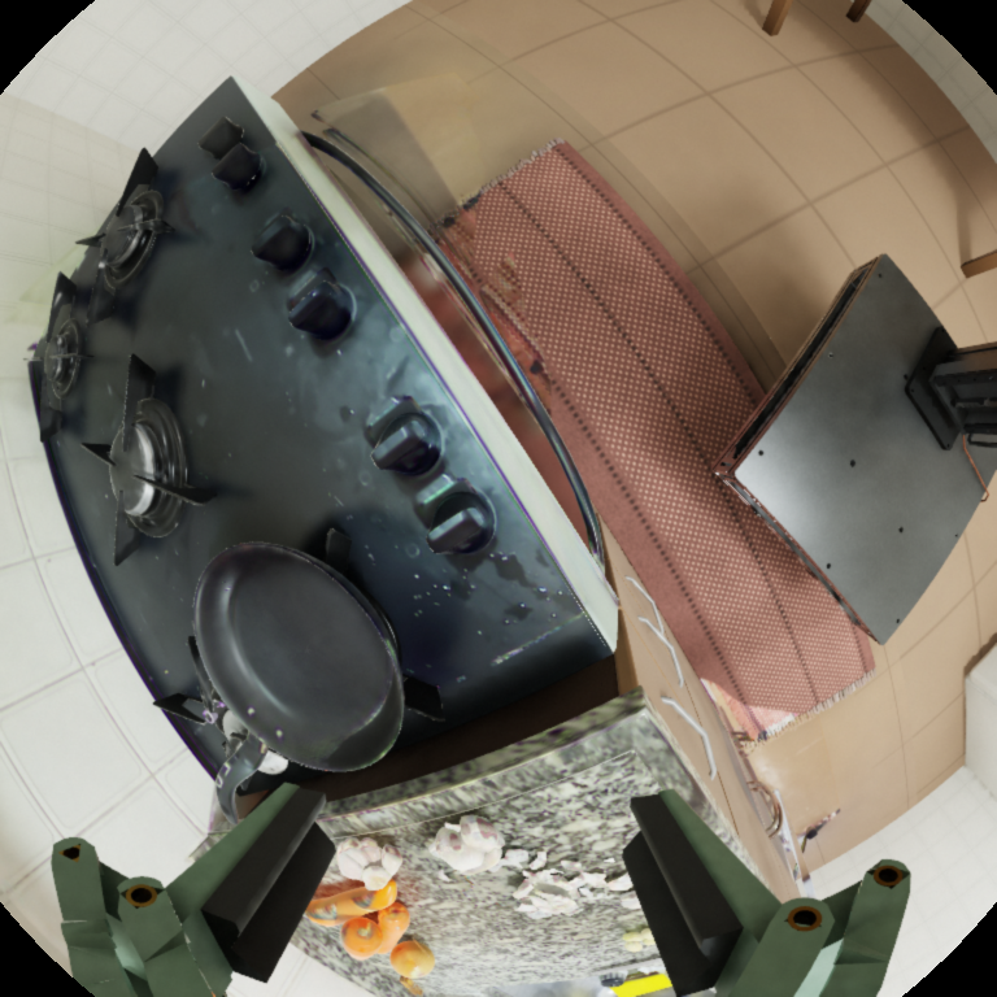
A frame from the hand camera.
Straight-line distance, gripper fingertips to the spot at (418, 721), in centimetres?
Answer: Approx. 26.1 cm.
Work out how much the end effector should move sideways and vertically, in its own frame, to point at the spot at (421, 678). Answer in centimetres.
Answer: Left by 5.6 cm / down by 4.0 cm.
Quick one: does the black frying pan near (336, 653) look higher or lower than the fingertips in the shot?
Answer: Higher.
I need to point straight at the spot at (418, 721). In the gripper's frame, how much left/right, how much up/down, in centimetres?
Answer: Left by 6.1 cm / down by 8.3 cm.
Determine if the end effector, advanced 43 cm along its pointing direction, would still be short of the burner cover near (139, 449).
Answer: No.
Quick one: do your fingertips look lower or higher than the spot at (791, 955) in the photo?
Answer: Higher.
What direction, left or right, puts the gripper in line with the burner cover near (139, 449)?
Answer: Left.
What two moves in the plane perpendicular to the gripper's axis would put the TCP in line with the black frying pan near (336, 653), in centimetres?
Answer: Left by 11.1 cm / down by 1.2 cm.
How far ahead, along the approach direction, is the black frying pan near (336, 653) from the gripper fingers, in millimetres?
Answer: Approx. 191 mm.
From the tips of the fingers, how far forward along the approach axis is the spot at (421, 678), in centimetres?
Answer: Approx. 22.8 cm.
